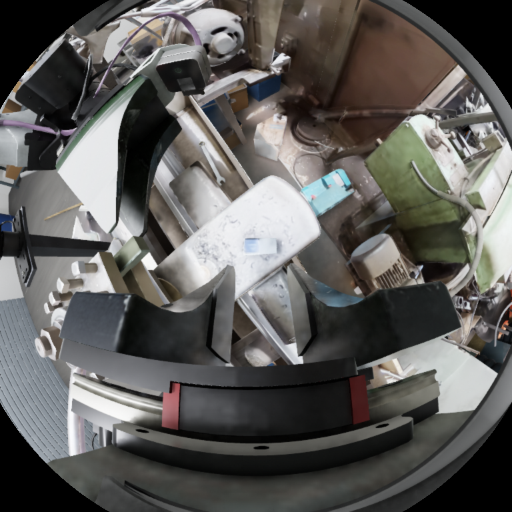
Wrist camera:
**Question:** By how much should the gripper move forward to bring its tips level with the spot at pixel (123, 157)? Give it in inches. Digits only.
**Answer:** 1.7

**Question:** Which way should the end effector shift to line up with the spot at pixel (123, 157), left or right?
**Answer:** left

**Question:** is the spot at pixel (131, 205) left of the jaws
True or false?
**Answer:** true

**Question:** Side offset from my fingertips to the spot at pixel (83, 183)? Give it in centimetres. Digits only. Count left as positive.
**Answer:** 12.7

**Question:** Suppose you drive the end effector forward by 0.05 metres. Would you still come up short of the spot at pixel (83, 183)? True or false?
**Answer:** false

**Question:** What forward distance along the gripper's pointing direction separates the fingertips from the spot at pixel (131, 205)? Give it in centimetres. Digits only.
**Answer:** 4.6

